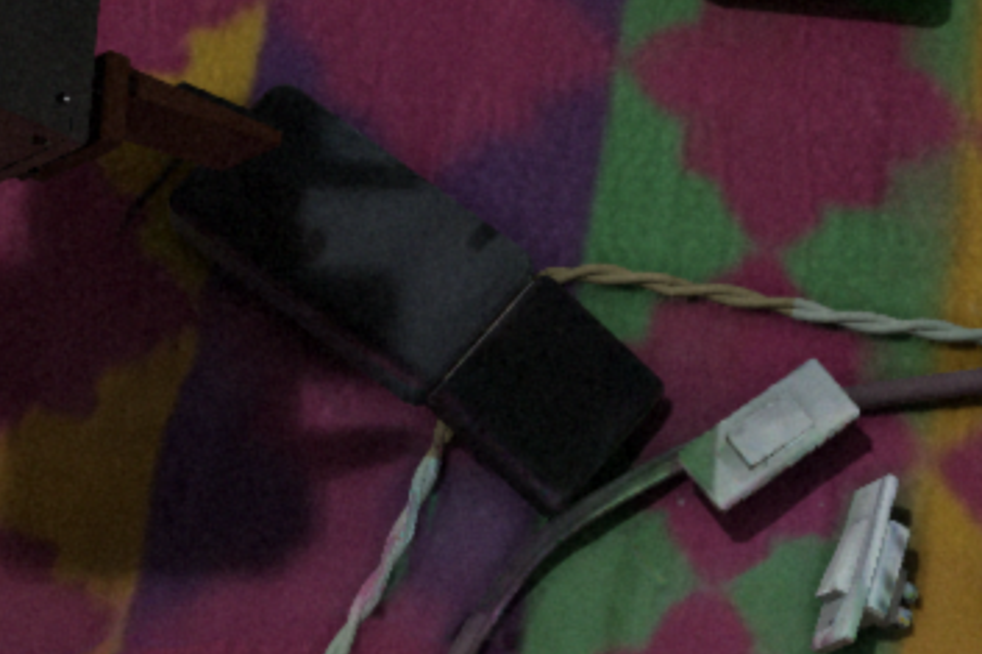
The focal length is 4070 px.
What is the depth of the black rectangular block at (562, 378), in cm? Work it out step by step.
Real size ≈ 5.8 cm
Edge pixels: (485, 461), (608, 330)
Apparent size = √((608 - 485)² + (461 - 330)²) = 180 px
Distance from the camera = focal length × real size / apparent size = 4070 × 5.8 / 180 = 131.1 cm
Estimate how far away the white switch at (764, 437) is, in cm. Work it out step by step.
Real size ≈ 5.6 cm
Edge pixels: (698, 484), (839, 385)
Apparent size = √((839 - 698)² + (484 - 385)²) = 172 px
Distance from the camera = focal length × real size / apparent size = 4070 × 5.6 / 172 = 132.5 cm
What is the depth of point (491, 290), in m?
1.315
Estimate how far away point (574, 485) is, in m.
1.284
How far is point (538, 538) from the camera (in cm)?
127.9
